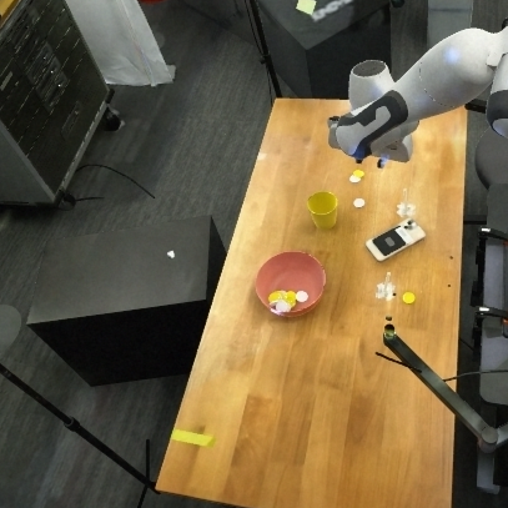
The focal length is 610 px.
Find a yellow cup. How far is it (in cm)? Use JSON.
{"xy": [323, 217], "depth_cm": 155.4}
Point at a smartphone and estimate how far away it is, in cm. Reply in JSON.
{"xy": [415, 235], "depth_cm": 154.6}
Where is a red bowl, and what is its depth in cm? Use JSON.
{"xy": [301, 273], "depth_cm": 153.2}
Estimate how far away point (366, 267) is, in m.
1.52
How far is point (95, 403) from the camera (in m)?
2.22
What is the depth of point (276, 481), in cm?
124.8
